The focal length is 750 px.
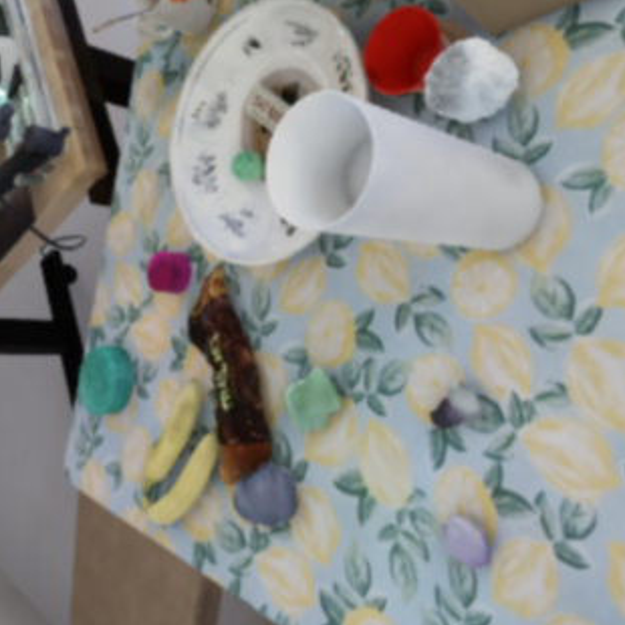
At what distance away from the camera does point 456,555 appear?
0.764m

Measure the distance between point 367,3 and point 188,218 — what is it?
0.356 meters

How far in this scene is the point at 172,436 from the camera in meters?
1.012

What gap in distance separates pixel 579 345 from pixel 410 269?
7.41 inches

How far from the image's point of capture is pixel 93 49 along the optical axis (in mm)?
1384

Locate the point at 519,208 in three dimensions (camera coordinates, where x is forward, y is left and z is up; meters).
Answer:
(0.697, -0.185, 0.099)

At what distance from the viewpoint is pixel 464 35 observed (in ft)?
2.573

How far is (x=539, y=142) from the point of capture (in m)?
0.734

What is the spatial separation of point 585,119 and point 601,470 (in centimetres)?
30.8

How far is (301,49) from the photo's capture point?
0.902m

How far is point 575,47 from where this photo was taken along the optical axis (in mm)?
710

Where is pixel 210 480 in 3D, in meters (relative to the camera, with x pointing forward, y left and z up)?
(1.014, 0.134, -0.203)

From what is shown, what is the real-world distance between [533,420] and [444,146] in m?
0.281

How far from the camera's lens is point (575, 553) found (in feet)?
2.362
